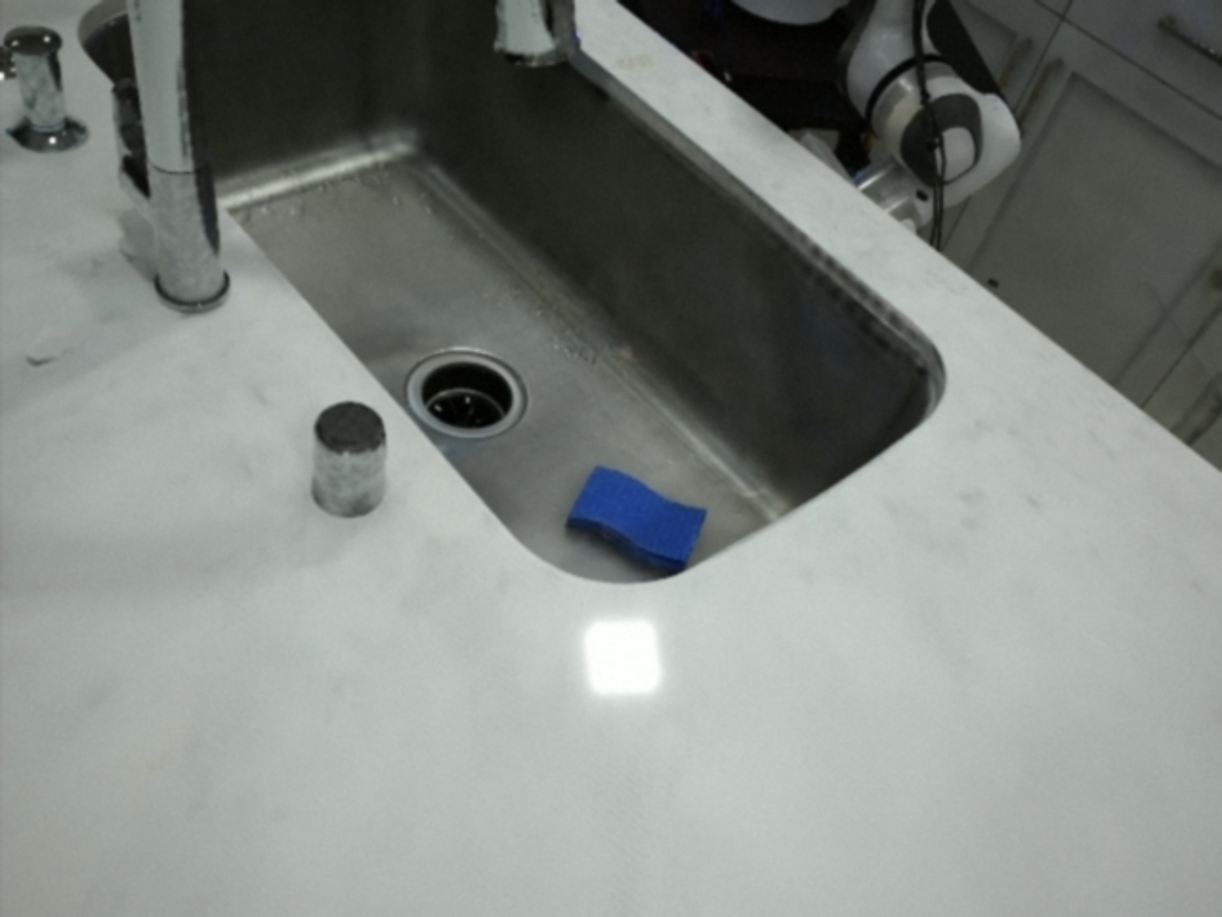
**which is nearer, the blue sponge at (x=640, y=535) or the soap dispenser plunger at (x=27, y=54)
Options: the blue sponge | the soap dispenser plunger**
the soap dispenser plunger

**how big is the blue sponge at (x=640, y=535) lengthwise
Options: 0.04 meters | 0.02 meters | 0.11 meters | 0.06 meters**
0.11 meters

